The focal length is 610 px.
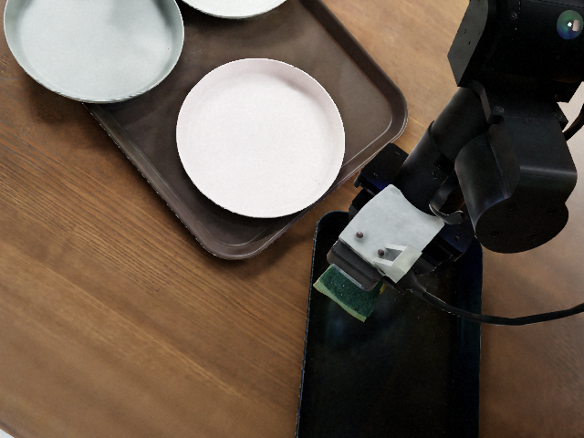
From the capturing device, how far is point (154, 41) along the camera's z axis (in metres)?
0.692

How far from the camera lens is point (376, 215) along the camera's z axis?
452 millimetres

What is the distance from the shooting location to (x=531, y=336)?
69.4cm

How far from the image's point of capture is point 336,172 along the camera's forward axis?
0.673 m

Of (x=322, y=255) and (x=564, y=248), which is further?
(x=564, y=248)

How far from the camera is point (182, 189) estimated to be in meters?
0.662

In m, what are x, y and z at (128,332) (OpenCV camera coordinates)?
(-0.166, 0.115, 0.620)

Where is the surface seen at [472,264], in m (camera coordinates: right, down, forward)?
(0.197, 0.049, 0.671)

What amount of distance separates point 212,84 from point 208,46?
0.051 meters

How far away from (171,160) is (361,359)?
29.6 cm

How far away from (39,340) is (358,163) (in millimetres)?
381

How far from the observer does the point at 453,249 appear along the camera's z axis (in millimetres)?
469

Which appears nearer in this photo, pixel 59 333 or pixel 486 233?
pixel 486 233

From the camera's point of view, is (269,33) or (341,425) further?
(269,33)

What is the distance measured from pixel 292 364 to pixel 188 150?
0.255m

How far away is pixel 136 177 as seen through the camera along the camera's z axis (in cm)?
66.0

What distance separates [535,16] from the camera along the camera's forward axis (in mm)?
356
